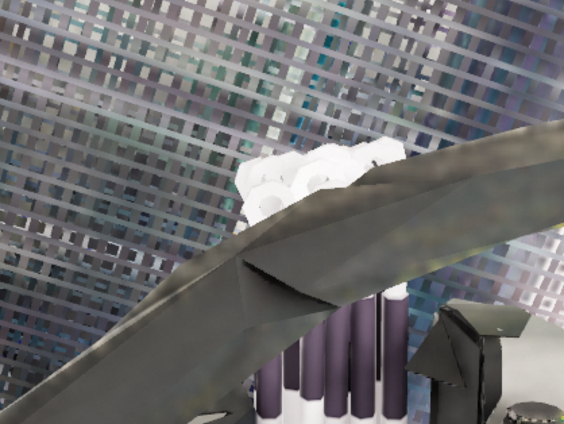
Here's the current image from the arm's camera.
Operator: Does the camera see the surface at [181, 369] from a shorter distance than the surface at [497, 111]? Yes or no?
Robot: Yes
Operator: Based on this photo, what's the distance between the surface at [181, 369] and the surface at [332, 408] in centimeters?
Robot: About 13.7 centimetres
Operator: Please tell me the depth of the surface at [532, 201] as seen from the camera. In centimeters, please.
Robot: About 5.8 centimetres
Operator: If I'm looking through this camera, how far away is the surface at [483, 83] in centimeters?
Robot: About 25.5 centimetres
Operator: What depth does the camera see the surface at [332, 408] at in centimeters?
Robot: About 18.2 centimetres
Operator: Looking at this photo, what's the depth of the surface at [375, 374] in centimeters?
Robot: About 18.3 centimetres
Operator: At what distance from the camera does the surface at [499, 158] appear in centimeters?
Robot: About 5.7 centimetres
